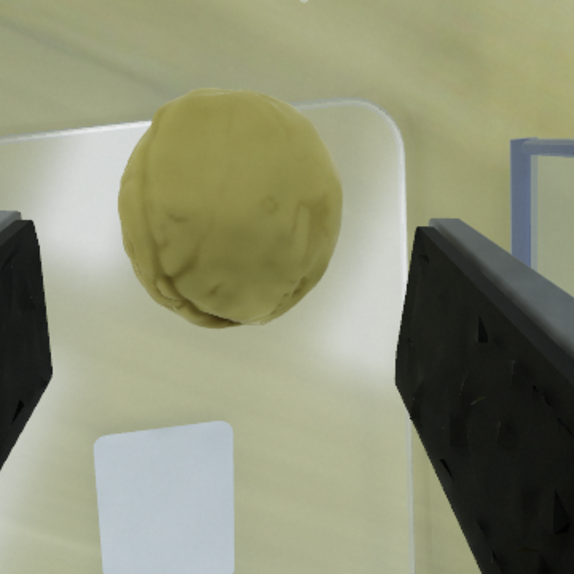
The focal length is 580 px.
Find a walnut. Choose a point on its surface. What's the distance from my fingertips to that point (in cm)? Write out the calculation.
Where the fingertips would meet: at (224, 304), depth ≈ 8.0 cm
Walnut: at (224, 203), depth ≈ 8.1 cm
Forward = object depth - fingertip depth = 8.1 - 8.0 = 0.1 cm
Right of the fingertips ≈ 0.0 cm
Down from the fingertips ≈ -1.4 cm
Distance = √(forward² + right² + down²) = √(0.1² + 0.0² + (-1.4)²) = 1.4 cm
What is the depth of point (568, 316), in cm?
4.9
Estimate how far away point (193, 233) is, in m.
0.08
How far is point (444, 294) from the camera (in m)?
0.06
